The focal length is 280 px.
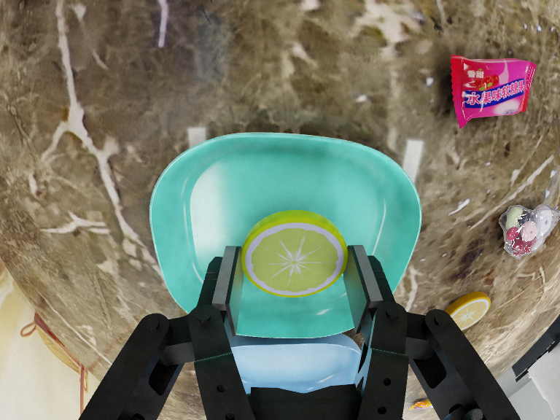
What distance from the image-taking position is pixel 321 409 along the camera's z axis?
0.063 meters

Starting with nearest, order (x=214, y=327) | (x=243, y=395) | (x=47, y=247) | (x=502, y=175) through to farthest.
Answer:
(x=243, y=395) < (x=214, y=327) < (x=502, y=175) < (x=47, y=247)

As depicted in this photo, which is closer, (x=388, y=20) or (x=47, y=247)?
(x=388, y=20)

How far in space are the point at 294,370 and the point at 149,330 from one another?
205mm

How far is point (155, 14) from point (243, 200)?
0.101 meters

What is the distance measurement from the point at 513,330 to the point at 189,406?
1.521 ft

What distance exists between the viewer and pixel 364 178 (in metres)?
0.133

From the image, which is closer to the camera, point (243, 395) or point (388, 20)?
point (243, 395)

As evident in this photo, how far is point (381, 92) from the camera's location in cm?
11.4

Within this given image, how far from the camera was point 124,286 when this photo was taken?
0.183m

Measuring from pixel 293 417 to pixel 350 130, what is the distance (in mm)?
116

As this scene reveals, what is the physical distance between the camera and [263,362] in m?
0.230

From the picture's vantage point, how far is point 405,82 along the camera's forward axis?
0.362 ft

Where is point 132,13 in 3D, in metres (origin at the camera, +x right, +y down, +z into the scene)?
(-0.067, -0.089, 0.092)

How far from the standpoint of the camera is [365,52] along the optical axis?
10.4 cm

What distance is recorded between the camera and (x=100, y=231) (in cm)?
15.6

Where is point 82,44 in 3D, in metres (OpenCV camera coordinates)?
(-0.098, -0.082, 0.096)
